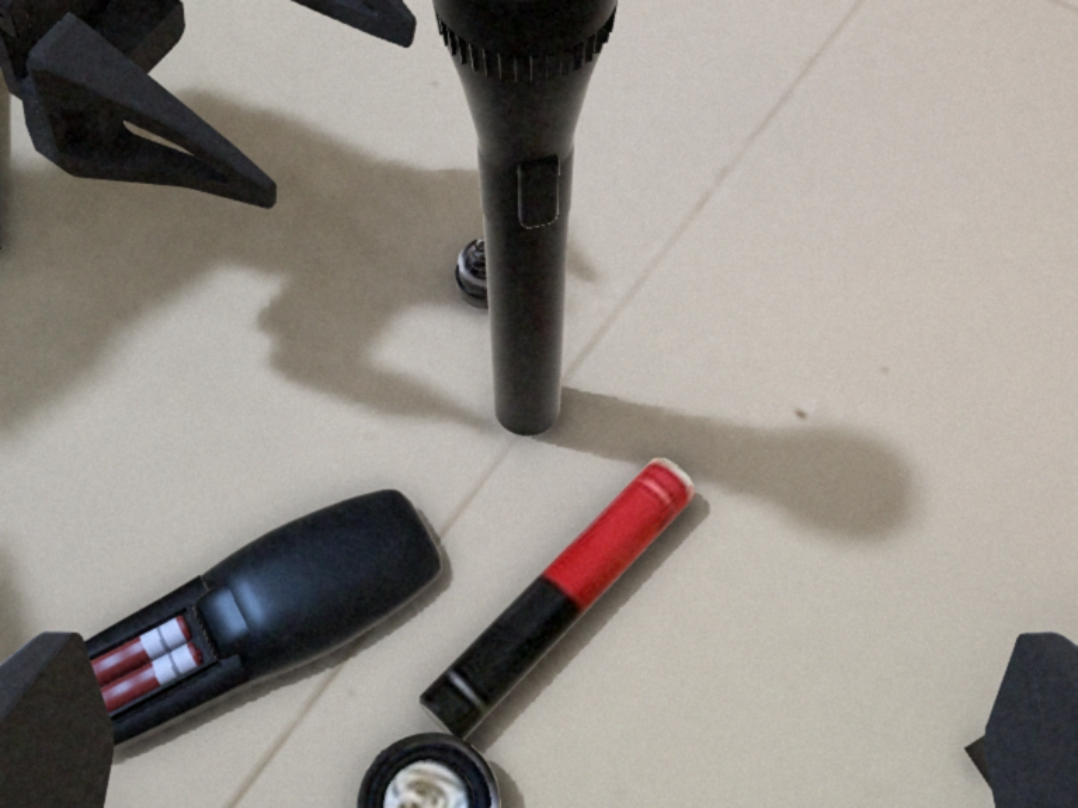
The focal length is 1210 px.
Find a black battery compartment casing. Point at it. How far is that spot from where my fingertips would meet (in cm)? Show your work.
Where the fingertips would meet: at (549, 682), depth ≈ 9.8 cm
Black battery compartment casing: at (303, 603), depth ≈ 44.5 cm
Forward = object depth - fingertip depth = 44.5 - 9.8 = 34.7 cm
Right of the fingertips ≈ -8.7 cm
Down from the fingertips ≈ 5.1 cm
Distance = √(forward² + right² + down²) = √(34.7² + (-8.7)² + 5.1²) = 36.1 cm
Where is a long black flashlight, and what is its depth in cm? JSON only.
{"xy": [508, 52], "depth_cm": 29.0}
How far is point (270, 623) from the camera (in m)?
0.44
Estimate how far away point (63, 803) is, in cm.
9.1
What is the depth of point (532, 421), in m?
0.49
